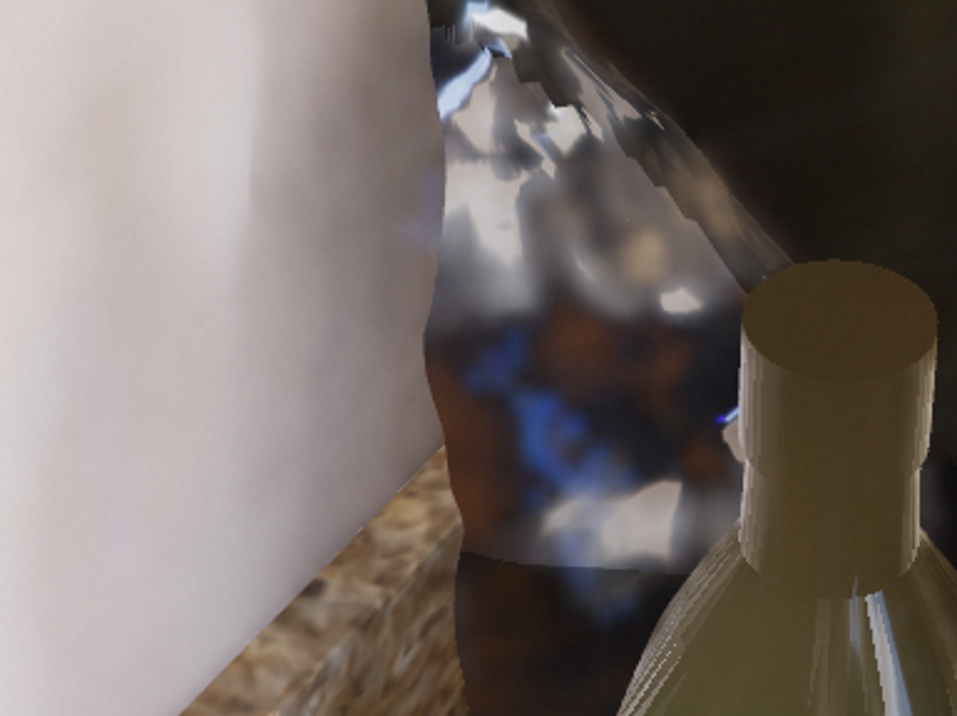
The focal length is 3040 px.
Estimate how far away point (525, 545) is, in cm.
64.7
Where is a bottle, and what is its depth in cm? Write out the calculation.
Location: (826, 379)
Endpoints: (827, 499), (844, 261)
Size in pixels = √((844 − 827)² + (499 − 261)²) = 239 px
Physical size ≈ 4.0 cm
Depth = focal length × physical size ÷ size in pixels = 3040 × 4.0 ÷ 239 = 50.9 cm
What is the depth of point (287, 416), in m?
0.698
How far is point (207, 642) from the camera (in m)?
0.699
